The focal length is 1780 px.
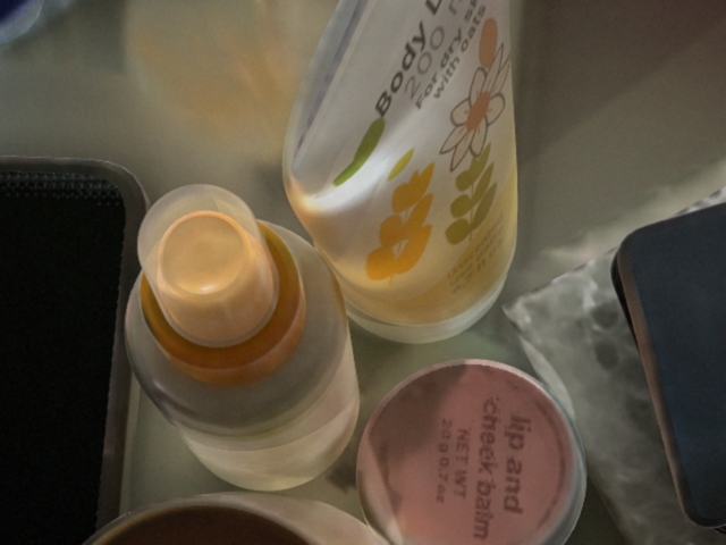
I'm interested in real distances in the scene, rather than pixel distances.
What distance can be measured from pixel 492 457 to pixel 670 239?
6.1 centimetres

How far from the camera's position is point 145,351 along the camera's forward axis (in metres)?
0.33

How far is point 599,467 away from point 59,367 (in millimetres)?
124

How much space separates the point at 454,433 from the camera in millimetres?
385

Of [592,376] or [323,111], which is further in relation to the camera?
[592,376]

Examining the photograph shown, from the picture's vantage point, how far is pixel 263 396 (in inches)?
12.74

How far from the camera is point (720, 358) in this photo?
0.37 m

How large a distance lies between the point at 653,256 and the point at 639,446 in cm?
4.8

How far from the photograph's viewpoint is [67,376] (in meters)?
0.41

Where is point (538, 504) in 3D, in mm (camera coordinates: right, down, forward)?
(38, 50, 381)

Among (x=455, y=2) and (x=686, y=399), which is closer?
(x=455, y=2)

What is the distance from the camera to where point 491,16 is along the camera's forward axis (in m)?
0.31

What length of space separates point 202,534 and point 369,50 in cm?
12.0

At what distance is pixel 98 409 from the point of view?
1.324ft

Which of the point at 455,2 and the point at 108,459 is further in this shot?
the point at 108,459

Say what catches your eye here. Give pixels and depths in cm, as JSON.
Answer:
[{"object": "brown round container", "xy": [332, 527], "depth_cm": 35.5}, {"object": "orange collared bottle", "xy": [290, 432], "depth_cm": 34.3}]

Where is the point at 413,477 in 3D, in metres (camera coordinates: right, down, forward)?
(0.011, 0.044, 0.383)

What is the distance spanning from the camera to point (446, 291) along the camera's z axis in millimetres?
364
